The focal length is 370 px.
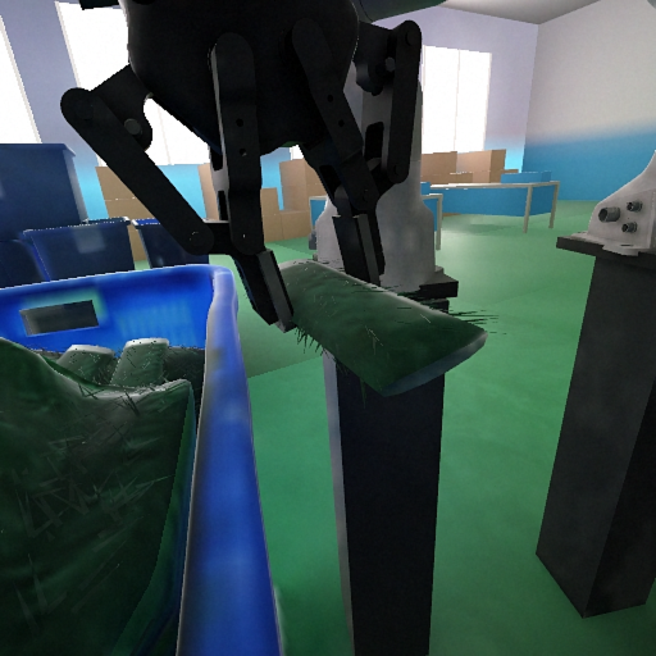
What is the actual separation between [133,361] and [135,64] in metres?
0.29

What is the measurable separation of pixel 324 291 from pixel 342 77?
0.275ft

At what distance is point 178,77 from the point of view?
0.12 metres

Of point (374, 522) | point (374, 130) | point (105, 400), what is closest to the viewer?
point (374, 130)

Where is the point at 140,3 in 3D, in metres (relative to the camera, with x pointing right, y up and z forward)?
(-0.056, 0.097, 0.111)

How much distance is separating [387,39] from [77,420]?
221 millimetres

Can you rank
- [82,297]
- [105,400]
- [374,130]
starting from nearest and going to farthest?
[374,130] < [105,400] < [82,297]

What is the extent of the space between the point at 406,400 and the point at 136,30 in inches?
17.31

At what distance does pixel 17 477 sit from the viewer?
0.458 ft

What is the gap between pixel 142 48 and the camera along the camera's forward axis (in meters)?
0.11

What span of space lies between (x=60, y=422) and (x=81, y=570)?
83 millimetres

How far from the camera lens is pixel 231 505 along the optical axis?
13.2cm

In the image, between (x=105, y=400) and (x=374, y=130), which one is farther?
(x=105, y=400)

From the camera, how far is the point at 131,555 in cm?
12.9

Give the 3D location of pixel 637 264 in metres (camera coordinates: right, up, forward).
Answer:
(0.435, 0.089, 0.521)

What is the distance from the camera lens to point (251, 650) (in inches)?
3.60

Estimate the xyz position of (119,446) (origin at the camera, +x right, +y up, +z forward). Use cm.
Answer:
(-9.6, -5.5, 17.1)

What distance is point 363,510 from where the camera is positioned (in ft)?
1.76

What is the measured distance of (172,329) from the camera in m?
0.54

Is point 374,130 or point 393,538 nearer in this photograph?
point 374,130

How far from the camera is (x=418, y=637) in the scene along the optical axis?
671 millimetres

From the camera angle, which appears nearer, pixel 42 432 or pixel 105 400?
pixel 42 432
